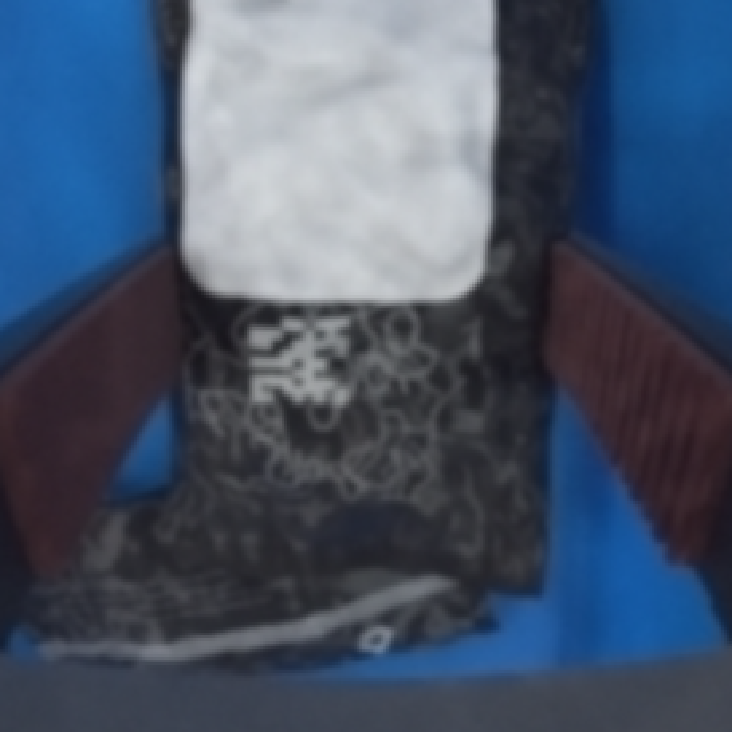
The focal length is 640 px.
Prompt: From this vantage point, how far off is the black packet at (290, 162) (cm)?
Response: 9.6 cm

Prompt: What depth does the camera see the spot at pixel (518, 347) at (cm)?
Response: 11.1 cm

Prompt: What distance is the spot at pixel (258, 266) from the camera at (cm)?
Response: 10.1 cm

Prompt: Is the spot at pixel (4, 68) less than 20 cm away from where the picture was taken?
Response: yep

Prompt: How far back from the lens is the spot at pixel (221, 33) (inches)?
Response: 3.6 in

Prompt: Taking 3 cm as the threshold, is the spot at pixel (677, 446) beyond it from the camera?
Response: yep

